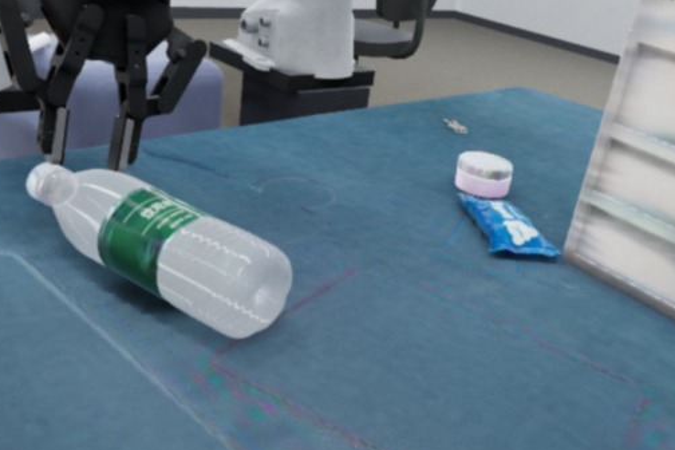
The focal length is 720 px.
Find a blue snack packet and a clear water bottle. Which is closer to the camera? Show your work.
Blue snack packet: at (502, 216), depth ~ 68.5 cm
Clear water bottle: at (232, 272), depth ~ 43.1 cm
Compare the depths: 43.1 < 68.5
Closer to the camera: clear water bottle
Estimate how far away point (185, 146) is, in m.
0.762
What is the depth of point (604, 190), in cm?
62.0
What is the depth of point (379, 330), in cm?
50.2
